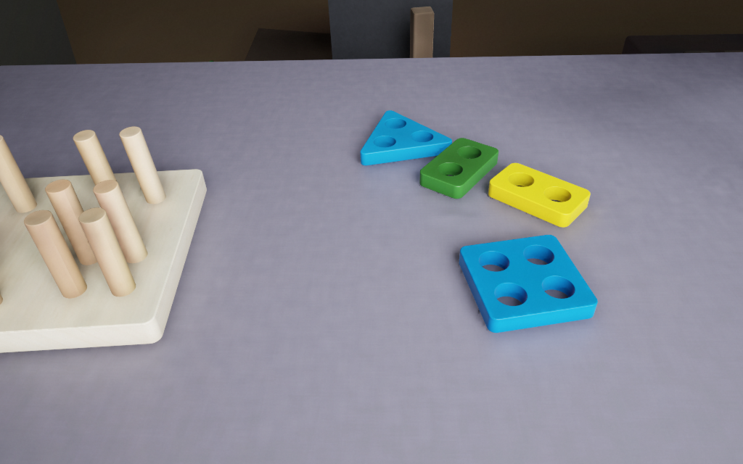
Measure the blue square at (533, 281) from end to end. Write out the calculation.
True span ≈ 4.6 cm
Edge pixels: (471, 291), (580, 274)
Span in the image = √((580 - 471)² + (291 - 274)²) = 110 px
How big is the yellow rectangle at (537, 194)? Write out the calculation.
True span ≈ 4.6 cm
Edge pixels: (493, 177), (582, 211)
Span in the image = √((582 - 493)² + (211 - 177)²) = 95 px
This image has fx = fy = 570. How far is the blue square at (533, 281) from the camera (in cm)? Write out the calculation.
Depth = focal length × true span / span in the image = 570 × 4.6 / 110 = 23.8 cm
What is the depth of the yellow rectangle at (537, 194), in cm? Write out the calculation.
Depth = focal length × true span / span in the image = 570 × 4.6 / 95 = 27.6 cm
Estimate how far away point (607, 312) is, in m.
0.229
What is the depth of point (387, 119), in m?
0.342
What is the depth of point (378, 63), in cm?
42.8
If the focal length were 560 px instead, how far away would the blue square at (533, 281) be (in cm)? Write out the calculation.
Depth = focal length × true span / span in the image = 560 × 4.6 / 110 = 23.4 cm
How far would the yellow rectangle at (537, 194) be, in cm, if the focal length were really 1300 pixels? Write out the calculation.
Depth = focal length × true span / span in the image = 1300 × 4.6 / 95 = 62.9 cm
